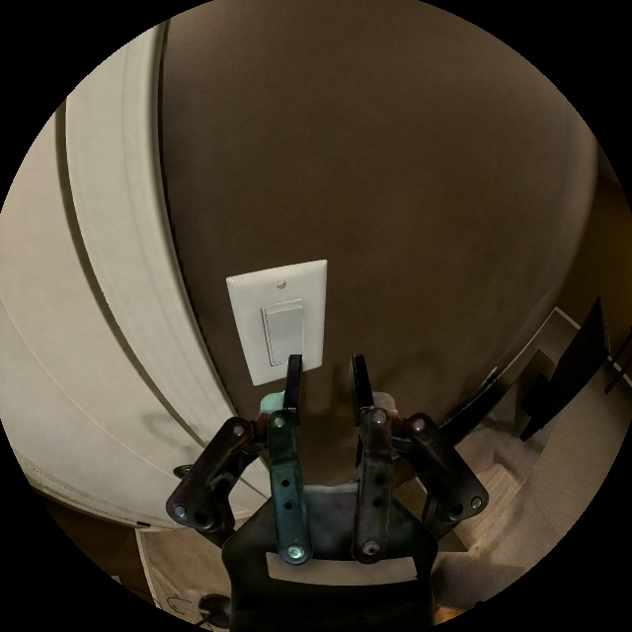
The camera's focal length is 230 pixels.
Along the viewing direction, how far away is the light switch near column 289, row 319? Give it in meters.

0.172 m.

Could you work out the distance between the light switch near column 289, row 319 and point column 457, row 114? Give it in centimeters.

24.9 cm.

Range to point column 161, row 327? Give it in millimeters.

129 mm.

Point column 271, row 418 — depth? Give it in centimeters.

9.3 cm.

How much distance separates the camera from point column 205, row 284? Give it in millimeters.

140 mm.

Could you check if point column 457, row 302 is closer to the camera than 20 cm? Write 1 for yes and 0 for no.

0

